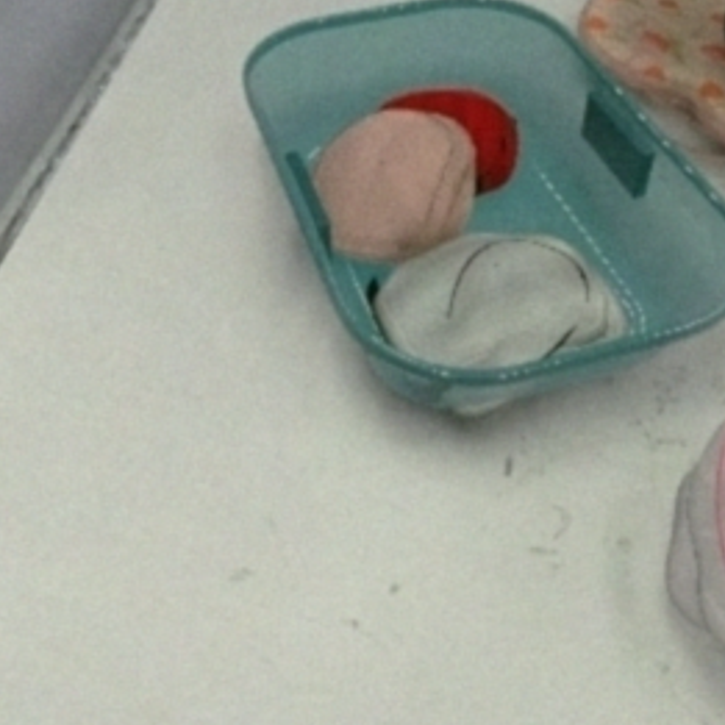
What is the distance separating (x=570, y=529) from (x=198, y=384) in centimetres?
23.0

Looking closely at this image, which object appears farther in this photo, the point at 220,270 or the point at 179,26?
the point at 179,26

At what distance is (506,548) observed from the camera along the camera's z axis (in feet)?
1.88

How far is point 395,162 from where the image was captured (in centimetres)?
67.7

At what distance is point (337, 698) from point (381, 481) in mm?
119

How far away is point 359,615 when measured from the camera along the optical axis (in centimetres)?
54.8

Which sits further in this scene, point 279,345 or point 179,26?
point 179,26

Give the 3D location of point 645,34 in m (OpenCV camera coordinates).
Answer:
(0.237, -0.274, 0.841)

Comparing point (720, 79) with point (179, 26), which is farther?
point (179, 26)

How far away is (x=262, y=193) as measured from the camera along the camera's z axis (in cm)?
75.4

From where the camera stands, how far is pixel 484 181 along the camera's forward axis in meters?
0.73

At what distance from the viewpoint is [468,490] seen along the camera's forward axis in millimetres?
595

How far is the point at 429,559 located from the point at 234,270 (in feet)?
0.80

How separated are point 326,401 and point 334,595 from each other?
0.400 feet

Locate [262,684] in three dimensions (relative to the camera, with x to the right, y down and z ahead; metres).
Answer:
(-0.049, 0.148, 0.525)

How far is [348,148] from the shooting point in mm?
698

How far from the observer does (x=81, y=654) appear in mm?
533
